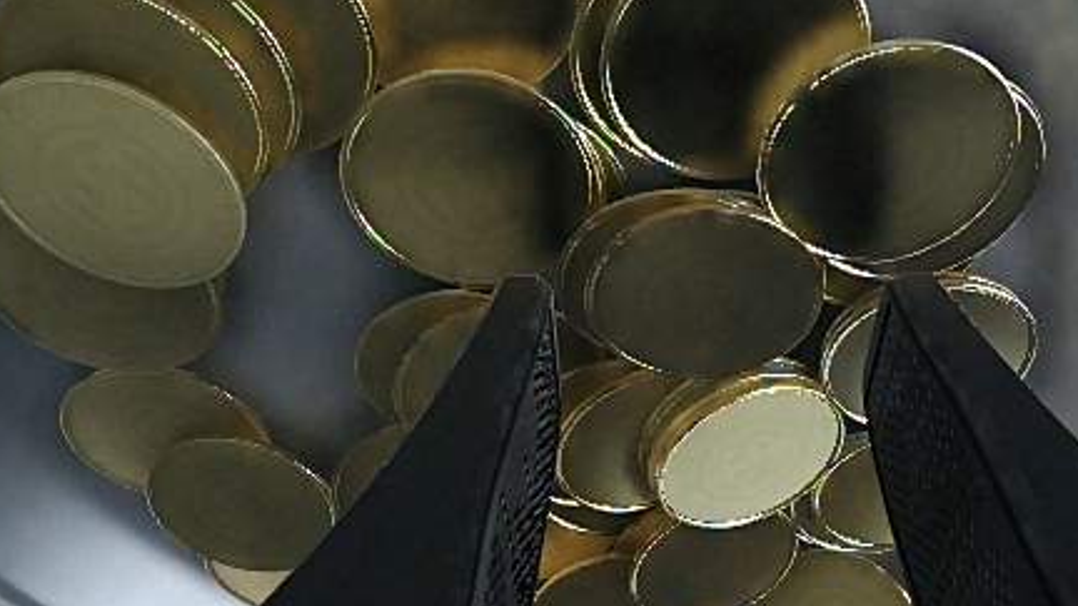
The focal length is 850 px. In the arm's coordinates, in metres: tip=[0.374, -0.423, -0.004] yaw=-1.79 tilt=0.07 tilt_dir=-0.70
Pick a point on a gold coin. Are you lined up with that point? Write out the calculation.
Gold coin: at (722, 260)
Where the gripper would land: (709, 277)
Error right in the picture ≈ 0.001 m
Error up in the picture ≈ 0.003 m
Picture right, in the arm's axes = (cos(yaw), sin(yaw)) = (cos(-1.79), sin(-1.79)) = (-0.217, -0.976)
Picture up, in the arm's axes = (-sin(yaw), cos(yaw)) = (0.976, -0.217)
Move = error right × picture right + error up × picture up = 0.001 × (-0.217, -0.976) + 0.003 × (0.976, -0.217) = (0.003, -0.002) m
Target = tip + move = (0.374, -0.423) + (0.003, -0.002) = (0.377, -0.425) m
Distance to move = √(0.003² + (-0.002)²) = 0.004 m
Lined up (within 0.02 m)? 0.004 < 0.02, so yes
